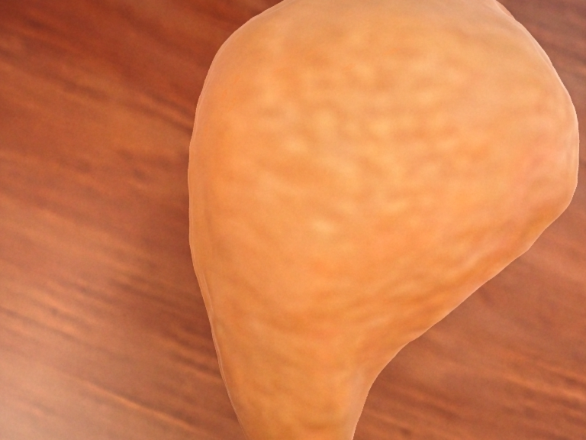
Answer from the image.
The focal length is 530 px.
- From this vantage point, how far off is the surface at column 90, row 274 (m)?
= 0.139
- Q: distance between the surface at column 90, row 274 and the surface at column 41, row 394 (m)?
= 0.032
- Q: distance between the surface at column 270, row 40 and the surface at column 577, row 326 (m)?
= 0.118
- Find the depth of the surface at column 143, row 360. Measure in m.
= 0.136
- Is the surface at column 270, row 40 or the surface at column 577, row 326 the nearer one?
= surface at column 270, row 40
